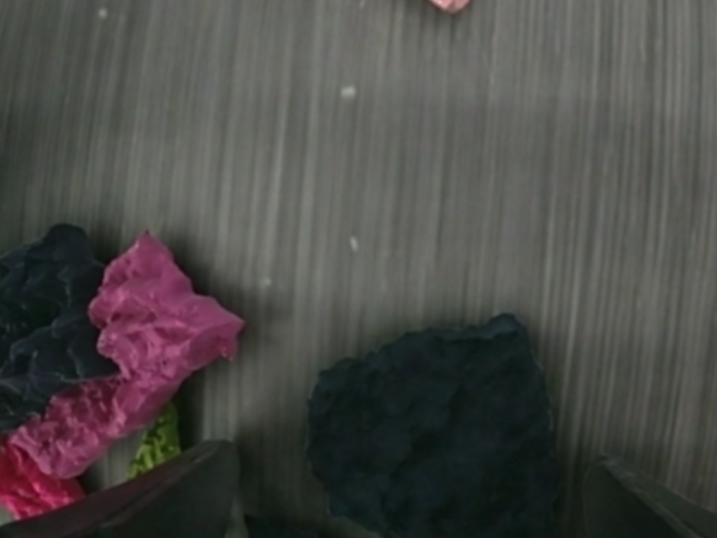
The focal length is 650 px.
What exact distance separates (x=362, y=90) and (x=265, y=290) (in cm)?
5.2

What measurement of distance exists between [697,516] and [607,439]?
5.4 centimetres

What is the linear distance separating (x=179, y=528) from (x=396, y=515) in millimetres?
53

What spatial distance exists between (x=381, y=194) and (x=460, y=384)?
0.155 ft

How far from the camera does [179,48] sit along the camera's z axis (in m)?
0.157

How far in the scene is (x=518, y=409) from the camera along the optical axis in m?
0.136

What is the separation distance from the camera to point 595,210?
14.4 centimetres

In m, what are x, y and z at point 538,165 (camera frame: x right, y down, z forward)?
(0.041, -0.025, 0.145)

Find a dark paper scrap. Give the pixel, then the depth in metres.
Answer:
(453, 466), 0.133 metres

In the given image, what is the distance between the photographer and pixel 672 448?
0.459 feet

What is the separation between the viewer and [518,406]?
136mm

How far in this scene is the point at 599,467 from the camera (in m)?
0.126

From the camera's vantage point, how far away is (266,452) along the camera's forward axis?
0.499 feet

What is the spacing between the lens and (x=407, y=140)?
149 mm

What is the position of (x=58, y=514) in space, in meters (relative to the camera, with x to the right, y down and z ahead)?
(-0.047, 0.036, 0.087)
